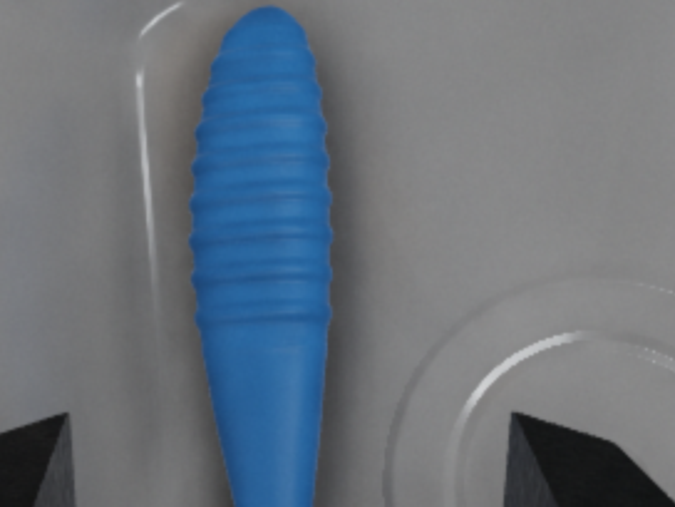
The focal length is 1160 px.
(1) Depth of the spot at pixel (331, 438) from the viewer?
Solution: 18.3 cm
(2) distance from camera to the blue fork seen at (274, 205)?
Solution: 17.3 cm
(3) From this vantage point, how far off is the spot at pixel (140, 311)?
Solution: 19.1 cm
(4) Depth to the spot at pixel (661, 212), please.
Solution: 18.0 cm
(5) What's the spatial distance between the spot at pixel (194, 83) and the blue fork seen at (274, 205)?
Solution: 3.8 cm
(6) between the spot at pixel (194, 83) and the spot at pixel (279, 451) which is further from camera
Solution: The spot at pixel (194, 83)
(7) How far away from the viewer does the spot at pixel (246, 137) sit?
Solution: 17.7 cm
